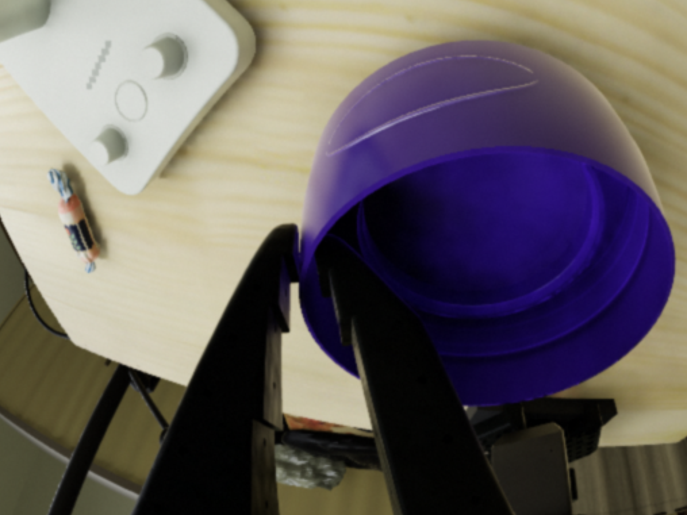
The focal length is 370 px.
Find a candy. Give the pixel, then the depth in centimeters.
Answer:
(83, 250), 15.7 centimeters

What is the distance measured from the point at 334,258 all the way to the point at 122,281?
0.571ft

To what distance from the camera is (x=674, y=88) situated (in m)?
0.073

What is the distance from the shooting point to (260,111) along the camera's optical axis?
0.111 meters

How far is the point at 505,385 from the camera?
9.7 centimetres

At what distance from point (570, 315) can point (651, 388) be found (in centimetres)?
16.0

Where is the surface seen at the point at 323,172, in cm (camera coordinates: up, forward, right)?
(1.6, 6.9, -0.4)

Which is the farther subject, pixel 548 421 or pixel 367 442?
pixel 367 442

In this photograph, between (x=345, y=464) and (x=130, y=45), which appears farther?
(x=345, y=464)

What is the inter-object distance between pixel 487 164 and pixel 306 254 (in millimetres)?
53

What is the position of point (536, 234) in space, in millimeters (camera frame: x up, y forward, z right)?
(7, 97, 56)

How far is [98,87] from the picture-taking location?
0.097 m

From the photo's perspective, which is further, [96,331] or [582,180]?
[96,331]

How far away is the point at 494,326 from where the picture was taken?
4.67 inches

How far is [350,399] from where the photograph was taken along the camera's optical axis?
21.9 centimetres

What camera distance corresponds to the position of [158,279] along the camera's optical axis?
17.7 centimetres

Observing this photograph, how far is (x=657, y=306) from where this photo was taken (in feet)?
0.191

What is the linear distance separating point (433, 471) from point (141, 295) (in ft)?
0.643
